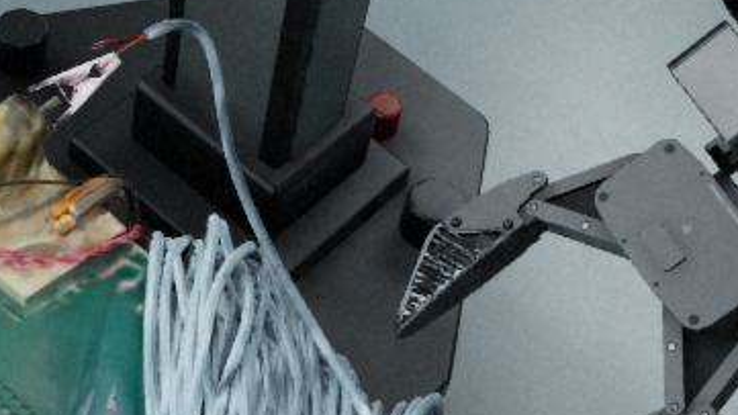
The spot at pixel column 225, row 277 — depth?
The estimated depth of the spot at pixel column 225, row 277 from the camera is 3.3 ft.
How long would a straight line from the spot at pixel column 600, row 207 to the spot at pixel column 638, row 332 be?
The distance from the spot at pixel column 600, row 207 to the spot at pixel column 638, row 332 is 4.2 ft.
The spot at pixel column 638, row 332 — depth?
The distance from the camera to the spot at pixel column 638, row 332 is 6.7 ft.
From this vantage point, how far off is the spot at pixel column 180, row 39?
The range from the camera to the spot at pixel column 180, row 39 is 5.2 ft.
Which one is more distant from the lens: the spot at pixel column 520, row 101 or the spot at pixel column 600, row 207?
Comparing the spot at pixel column 520, row 101 with the spot at pixel column 600, row 207, the object at greater depth is the spot at pixel column 520, row 101.
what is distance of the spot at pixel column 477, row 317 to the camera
From the viewpoint of this photo, the spot at pixel column 477, row 317 is 6.7 ft away.
